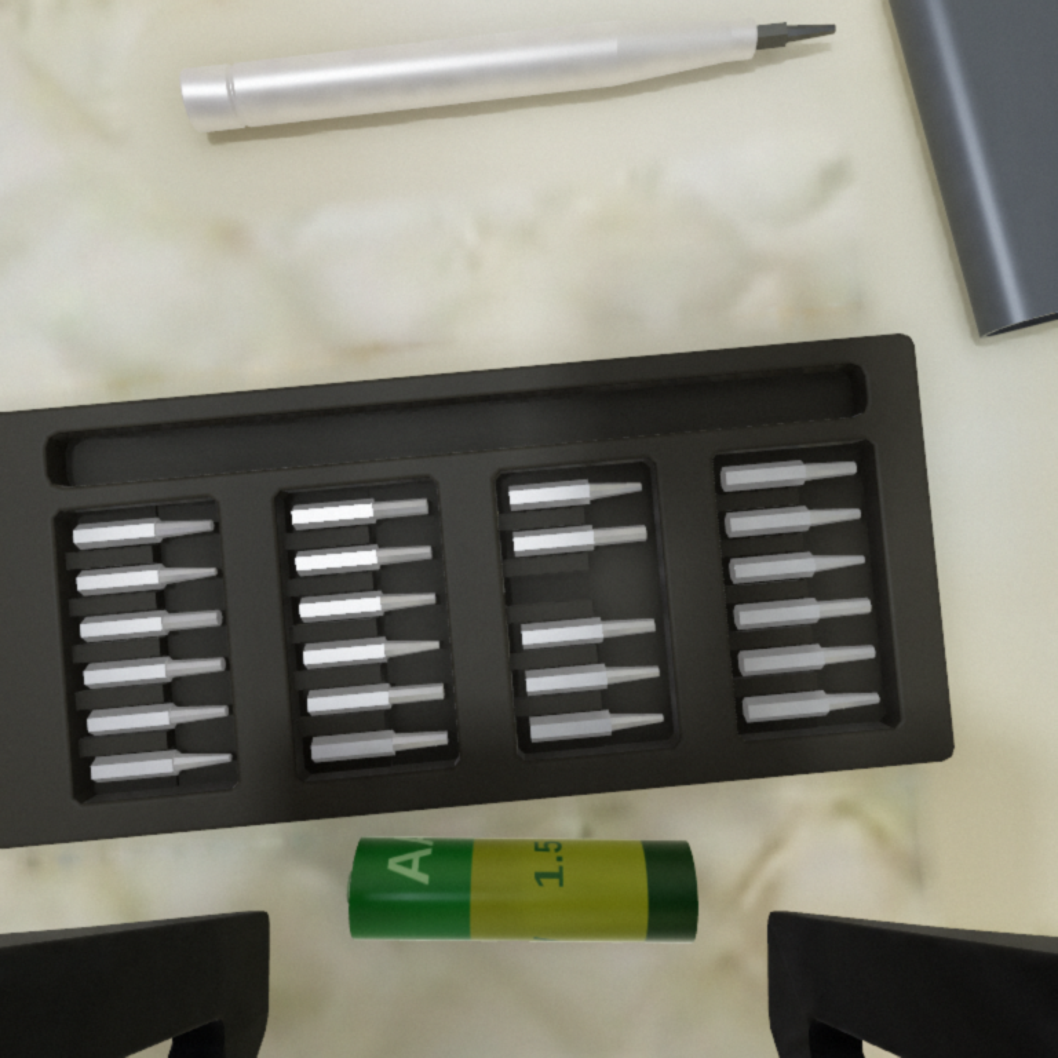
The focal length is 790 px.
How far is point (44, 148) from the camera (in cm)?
12.8
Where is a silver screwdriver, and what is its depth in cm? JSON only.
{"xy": [317, 77], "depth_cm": 11.9}
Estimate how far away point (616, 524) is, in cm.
12.3
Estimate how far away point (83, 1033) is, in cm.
6.1
